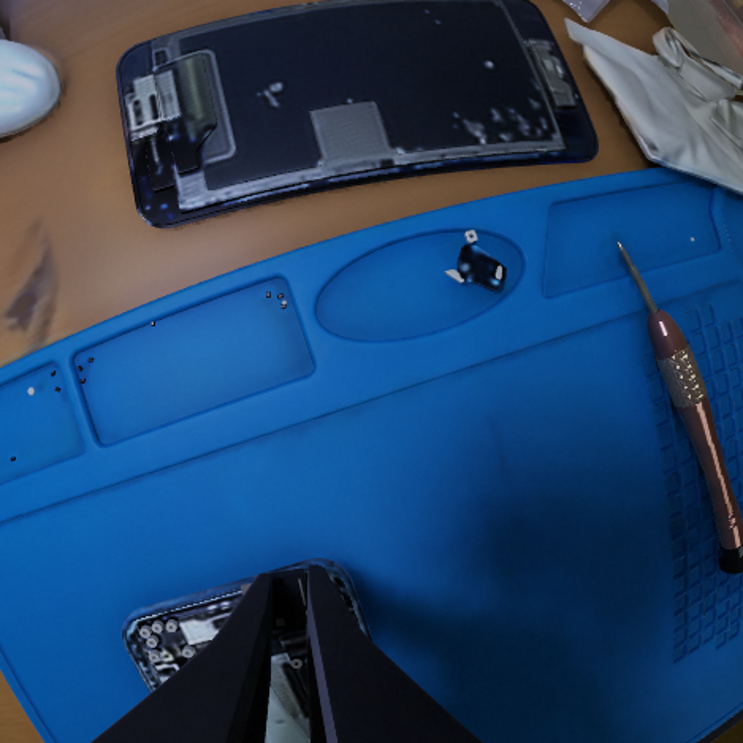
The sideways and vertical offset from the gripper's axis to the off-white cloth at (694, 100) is 136 millimetres right and 137 millimetres up.
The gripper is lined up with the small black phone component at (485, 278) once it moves 49 millimetres right and 66 millimetres up.
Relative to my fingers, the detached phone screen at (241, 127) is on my left.
